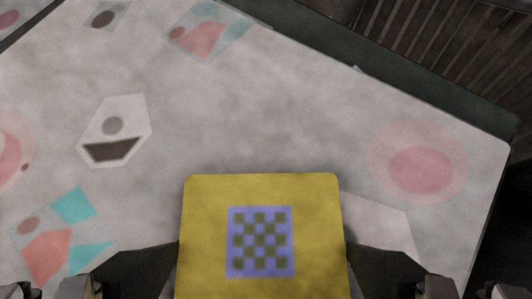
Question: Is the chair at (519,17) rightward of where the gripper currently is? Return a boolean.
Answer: true

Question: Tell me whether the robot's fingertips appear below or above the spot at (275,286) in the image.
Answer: above

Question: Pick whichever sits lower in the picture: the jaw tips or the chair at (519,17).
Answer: the jaw tips

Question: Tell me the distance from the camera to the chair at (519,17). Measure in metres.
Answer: 0.335

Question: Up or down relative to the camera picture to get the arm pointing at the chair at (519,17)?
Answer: up

